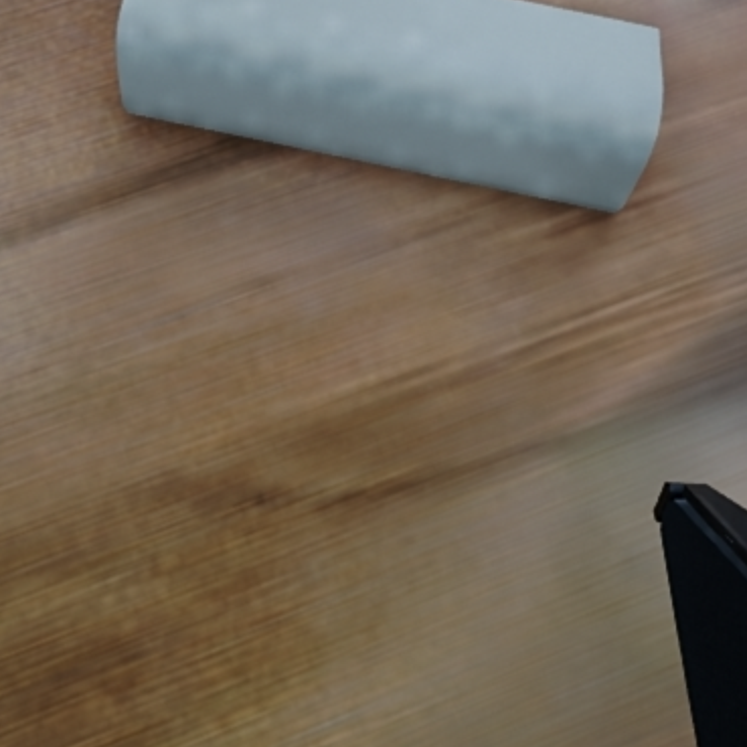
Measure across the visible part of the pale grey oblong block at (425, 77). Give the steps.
Actual size ≈ 16.6 cm
Edge pixels: (119, 15), (659, 125)
Size in the image = sqrt((659 - 119)^2 + (125 - 15)^2) = 551 px
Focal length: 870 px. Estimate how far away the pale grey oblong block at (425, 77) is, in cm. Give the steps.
Distance from the camera = focal length * actual size / size in the image = 870 * 16.6 / 551 = 26.2 cm
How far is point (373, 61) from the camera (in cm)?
26.1
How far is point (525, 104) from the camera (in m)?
0.260
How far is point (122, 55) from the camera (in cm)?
26.6
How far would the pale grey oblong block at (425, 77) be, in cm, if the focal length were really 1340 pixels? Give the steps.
Distance from the camera = focal length * actual size / size in the image = 1340 * 16.6 / 551 = 40.4 cm
